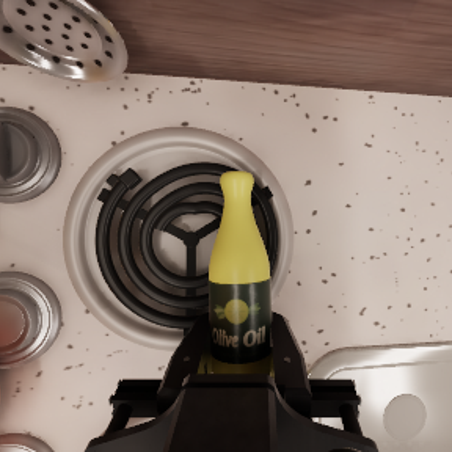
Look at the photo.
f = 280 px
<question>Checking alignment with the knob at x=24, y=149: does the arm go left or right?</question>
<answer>left</answer>
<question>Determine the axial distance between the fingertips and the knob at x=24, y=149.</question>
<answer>30mm</answer>
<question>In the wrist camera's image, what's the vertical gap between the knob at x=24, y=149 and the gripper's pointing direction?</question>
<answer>up 97mm</answer>
